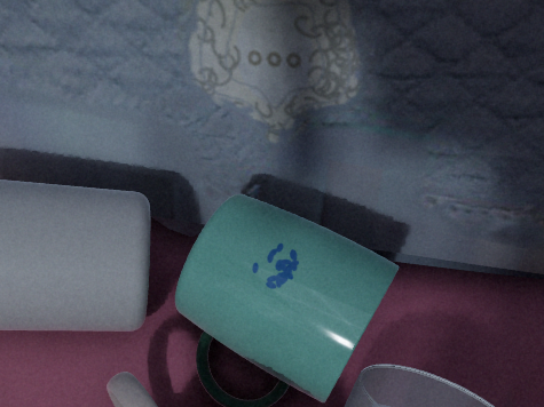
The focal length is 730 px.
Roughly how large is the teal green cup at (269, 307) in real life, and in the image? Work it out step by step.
Actual span ≈ 10.8 cm
Endpoints: (221, 404), (313, 221)
Apparent span = √((313 - 221)² + (404 - 221)²) = 205 px
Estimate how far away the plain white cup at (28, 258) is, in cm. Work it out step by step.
Actual span ≈ 7.5 cm
Endpoints: (28, 330), (29, 181)
Apparent span = √((29 - 28)² + (330 - 181)²) = 149 px
Depth = focal length · actual span / apparent span = 730 · 7.5 / 149 = 36.7 cm
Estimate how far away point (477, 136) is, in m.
0.397
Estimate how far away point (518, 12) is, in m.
0.353
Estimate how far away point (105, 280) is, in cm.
35.1
